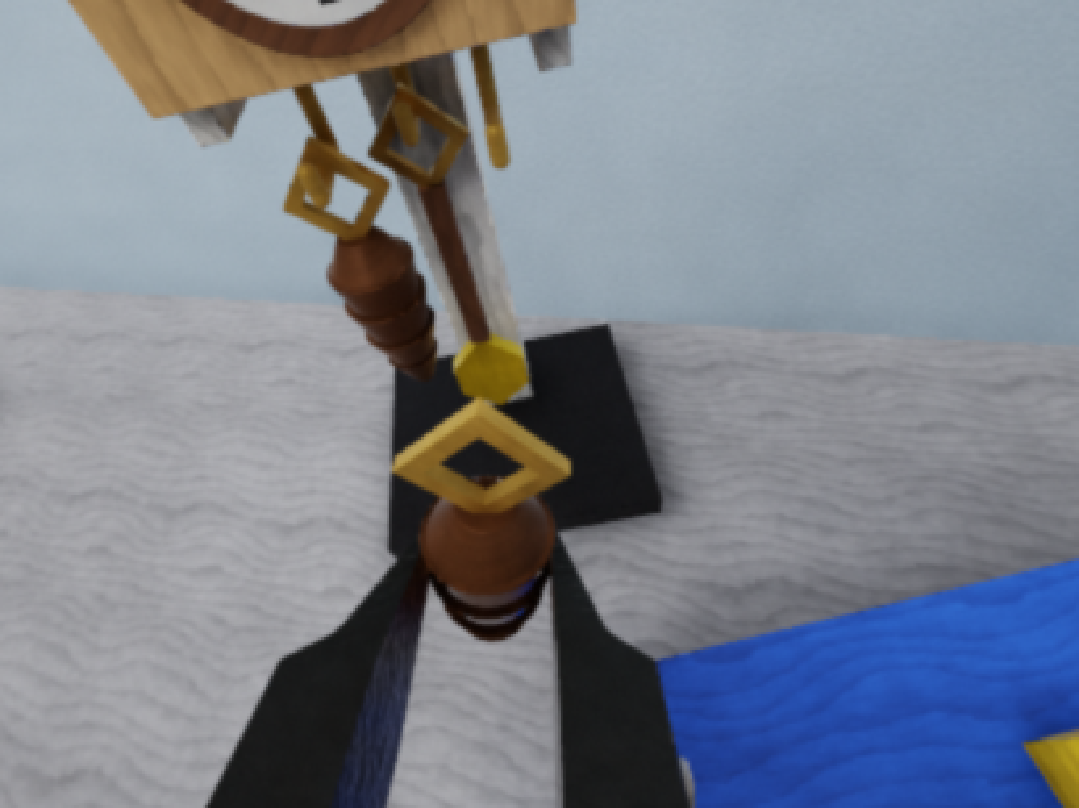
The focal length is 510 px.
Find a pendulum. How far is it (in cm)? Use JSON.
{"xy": [493, 361], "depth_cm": 18.4}
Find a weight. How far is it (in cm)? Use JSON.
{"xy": [488, 530], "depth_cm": 7.7}
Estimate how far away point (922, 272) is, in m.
0.312
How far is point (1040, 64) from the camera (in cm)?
23.0
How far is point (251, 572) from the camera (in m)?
0.220
